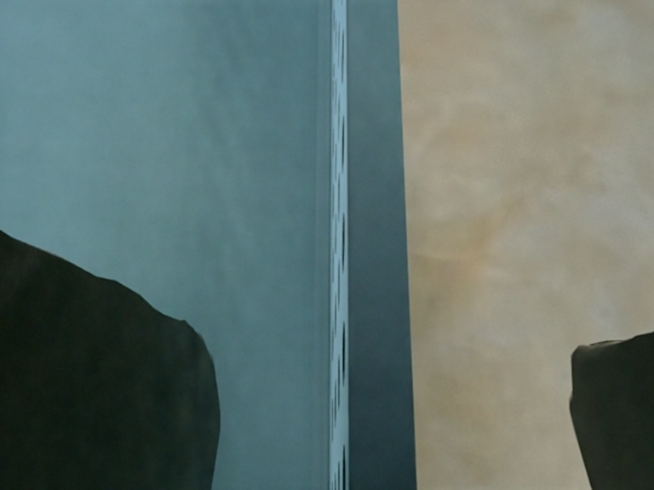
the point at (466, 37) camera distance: 34.0 cm
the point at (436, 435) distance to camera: 26.9 cm
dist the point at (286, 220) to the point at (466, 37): 20.5 cm
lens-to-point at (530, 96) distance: 32.6 cm
